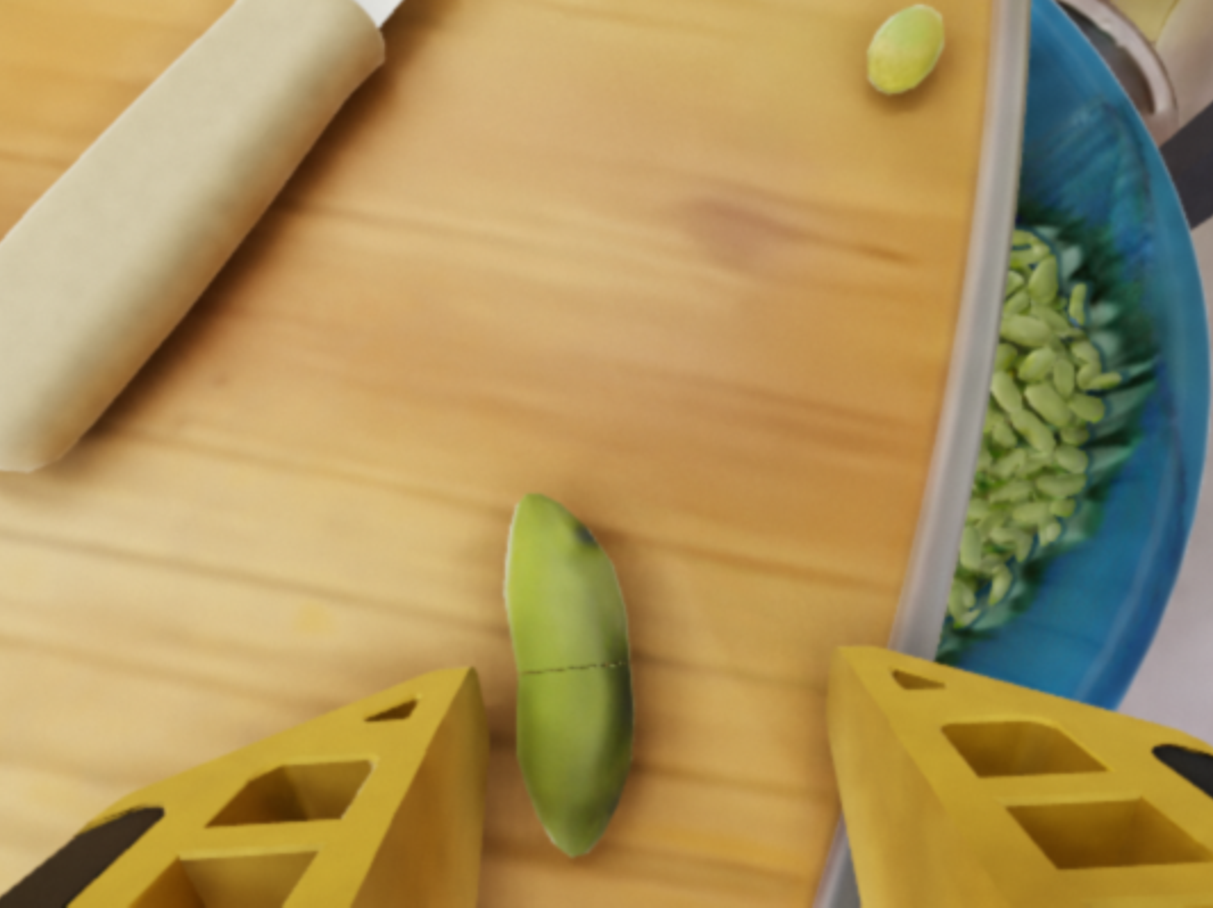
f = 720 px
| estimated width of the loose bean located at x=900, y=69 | 1.0 centimeters |
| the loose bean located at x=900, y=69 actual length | 1.5 centimeters |
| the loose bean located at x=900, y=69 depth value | 11.0 centimeters |
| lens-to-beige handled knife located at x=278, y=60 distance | 9.9 centimeters |
